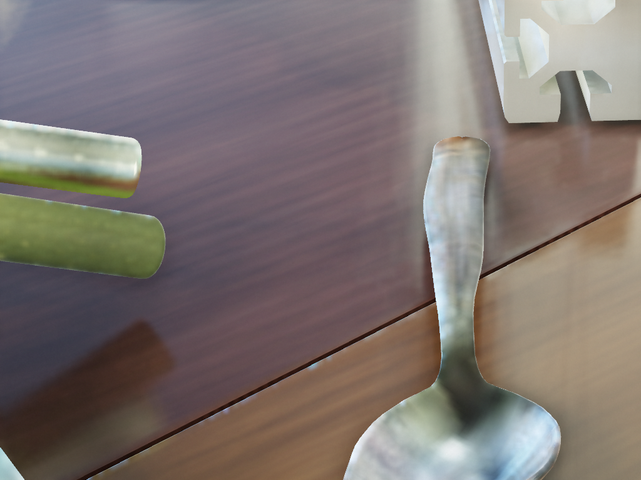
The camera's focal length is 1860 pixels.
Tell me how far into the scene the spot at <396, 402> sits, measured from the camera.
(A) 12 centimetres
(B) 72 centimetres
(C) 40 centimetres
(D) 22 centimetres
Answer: C
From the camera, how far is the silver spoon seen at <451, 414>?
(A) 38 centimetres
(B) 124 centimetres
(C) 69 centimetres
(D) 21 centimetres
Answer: A
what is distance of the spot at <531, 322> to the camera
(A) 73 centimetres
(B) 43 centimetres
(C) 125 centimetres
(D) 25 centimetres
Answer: B
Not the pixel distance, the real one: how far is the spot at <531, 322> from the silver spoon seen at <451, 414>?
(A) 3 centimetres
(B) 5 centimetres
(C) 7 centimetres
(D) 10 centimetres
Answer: B
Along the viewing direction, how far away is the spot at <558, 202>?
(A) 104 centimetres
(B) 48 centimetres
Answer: B
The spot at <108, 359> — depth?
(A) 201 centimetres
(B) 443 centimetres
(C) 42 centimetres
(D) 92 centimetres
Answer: C
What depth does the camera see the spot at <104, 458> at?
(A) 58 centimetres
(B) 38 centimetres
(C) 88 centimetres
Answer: B
